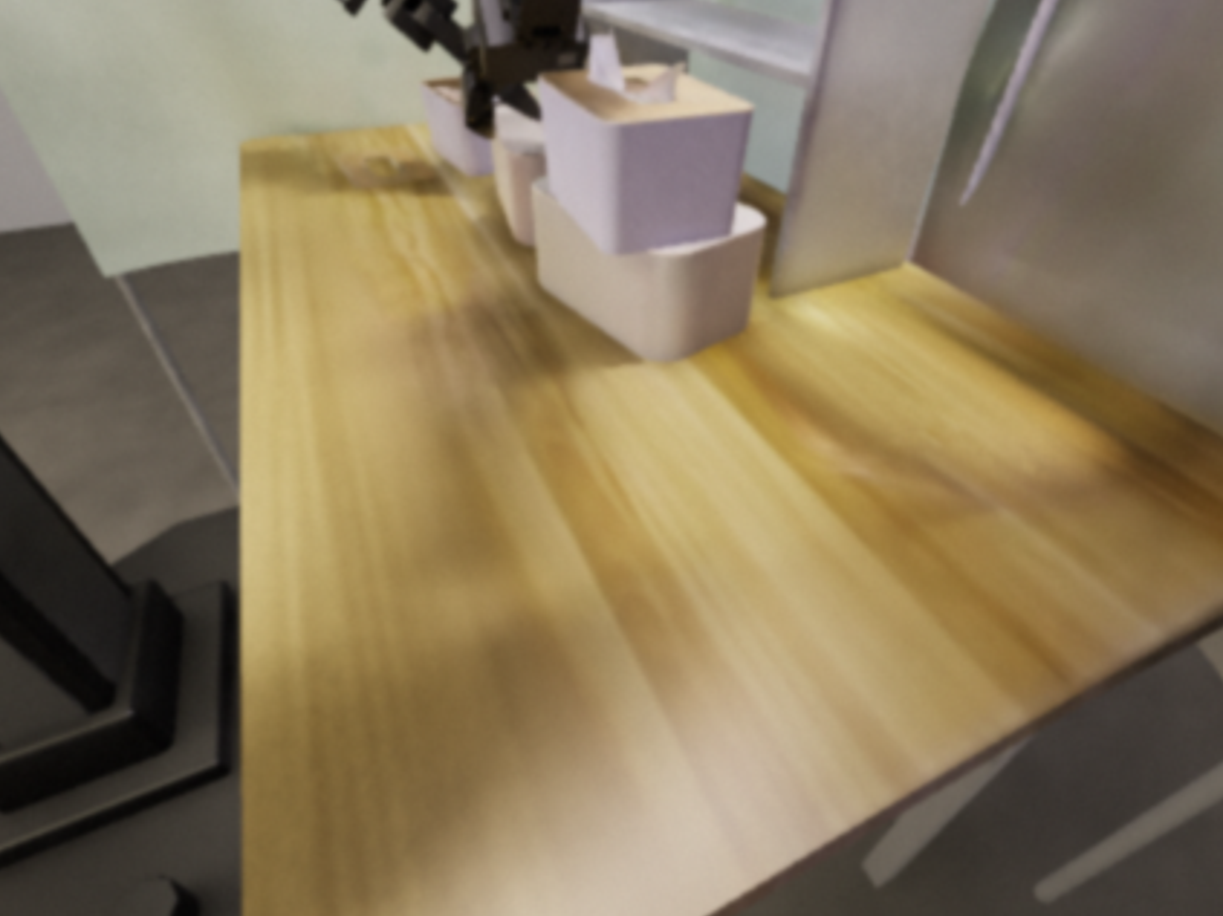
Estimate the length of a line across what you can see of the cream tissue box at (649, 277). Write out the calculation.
Real span ≈ 18.3 cm
Edges: (538, 262), (754, 293)
Span in pixels = √((754 − 538)² + (293 − 262)²) = 218 px
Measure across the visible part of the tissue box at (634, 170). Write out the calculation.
Real span ≈ 8.0 cm
Edges: (623, 253), (642, 118)
Span in pixels = √((642 − 623)² + (253 − 118)²) = 136 px
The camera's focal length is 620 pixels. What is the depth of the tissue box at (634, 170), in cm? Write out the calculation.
Depth = focal length × real span / span in pixels = 620 × 8.0 / 136 = 36.5 cm
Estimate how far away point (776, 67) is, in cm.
45.7
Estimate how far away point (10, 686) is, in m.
0.532
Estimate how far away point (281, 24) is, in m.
0.810
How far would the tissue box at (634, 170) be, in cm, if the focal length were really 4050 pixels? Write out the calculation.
Depth = focal length × real span / span in pixels = 4050 × 8.0 / 136 = 238.2 cm
